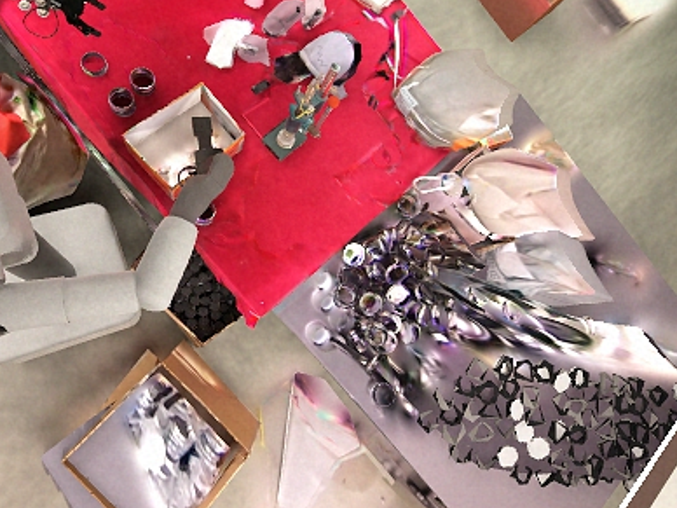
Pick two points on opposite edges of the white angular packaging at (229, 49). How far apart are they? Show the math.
Physical size ≈ 17.1 cm
Endpoints: (229, 19), (229, 68)
Apparent size = 68 - 19 = 49 px
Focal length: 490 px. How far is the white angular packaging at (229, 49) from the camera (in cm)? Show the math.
Depth = focal length · physical size / apparent size = 490 · 17.1 / 49 = 171.0 cm
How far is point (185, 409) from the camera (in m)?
1.801
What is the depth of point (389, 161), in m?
1.745
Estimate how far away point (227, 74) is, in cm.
163.5
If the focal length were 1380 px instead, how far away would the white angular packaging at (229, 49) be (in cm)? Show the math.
Depth = focal length · physical size / apparent size = 1380 · 17.1 / 49 = 481.6 cm
